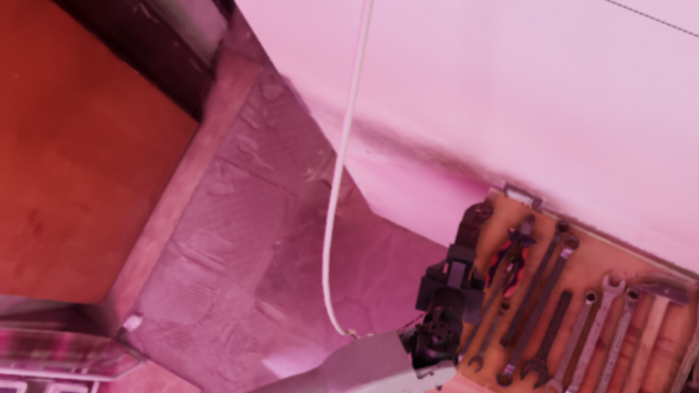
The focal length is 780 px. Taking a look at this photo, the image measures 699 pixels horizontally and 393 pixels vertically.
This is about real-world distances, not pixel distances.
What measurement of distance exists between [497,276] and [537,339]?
12.3 centimetres

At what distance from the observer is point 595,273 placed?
1293 mm

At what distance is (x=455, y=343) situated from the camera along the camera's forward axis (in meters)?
1.112

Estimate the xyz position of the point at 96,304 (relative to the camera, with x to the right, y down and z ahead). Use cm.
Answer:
(-86.2, 37.1, 269.7)

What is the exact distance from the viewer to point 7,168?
6.334 ft

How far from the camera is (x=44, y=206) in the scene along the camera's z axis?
84.58 inches

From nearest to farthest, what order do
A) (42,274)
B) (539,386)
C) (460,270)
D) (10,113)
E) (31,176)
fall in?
1. (460,270)
2. (539,386)
3. (10,113)
4. (31,176)
5. (42,274)

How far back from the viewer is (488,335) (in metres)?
1.289

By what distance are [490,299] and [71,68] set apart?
126.3 centimetres

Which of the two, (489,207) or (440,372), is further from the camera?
(489,207)

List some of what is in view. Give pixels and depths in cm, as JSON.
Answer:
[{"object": "spanner", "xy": [568, 252], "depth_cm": 129.1}]

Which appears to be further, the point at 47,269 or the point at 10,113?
the point at 47,269

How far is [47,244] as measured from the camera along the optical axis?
2.246m

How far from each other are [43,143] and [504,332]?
1318 mm

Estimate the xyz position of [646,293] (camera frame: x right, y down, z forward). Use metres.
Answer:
(0.493, 0.162, 1.276)

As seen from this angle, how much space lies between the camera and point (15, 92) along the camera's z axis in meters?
1.840

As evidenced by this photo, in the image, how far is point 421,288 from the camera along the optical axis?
123.3 centimetres

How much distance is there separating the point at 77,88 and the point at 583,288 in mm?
1402
